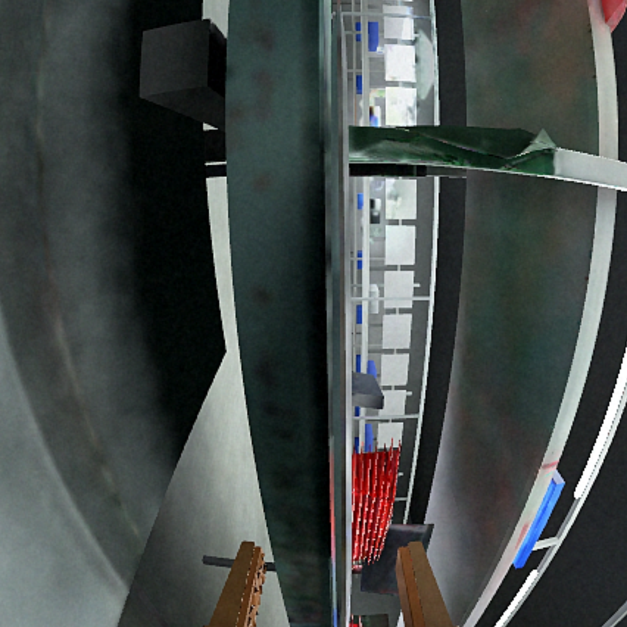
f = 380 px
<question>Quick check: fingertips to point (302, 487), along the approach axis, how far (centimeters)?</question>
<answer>Roughly 5.3 centimeters ahead of the tips.</answer>
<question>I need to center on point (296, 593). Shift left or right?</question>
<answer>Left, as far as I can tell.</answer>
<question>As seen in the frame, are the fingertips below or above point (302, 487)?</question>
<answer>The fingertips appear below point (302, 487) in the frame.</answer>
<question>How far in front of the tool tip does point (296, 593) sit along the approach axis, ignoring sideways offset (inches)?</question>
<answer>Around 2.6 inches to go.</answer>
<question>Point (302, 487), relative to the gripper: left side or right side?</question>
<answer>Hmm, left.</answer>
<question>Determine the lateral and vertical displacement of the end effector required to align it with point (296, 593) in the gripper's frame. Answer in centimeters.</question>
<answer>To line the gripper up with point (296, 593) in its own frame, it should move 2.3 centimeters to the left and 11.6 centimeters down.</answer>
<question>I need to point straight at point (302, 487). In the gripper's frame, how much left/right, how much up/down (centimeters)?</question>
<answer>Shift 1.4 centimeters to the left and 1.3 centimeters down.</answer>
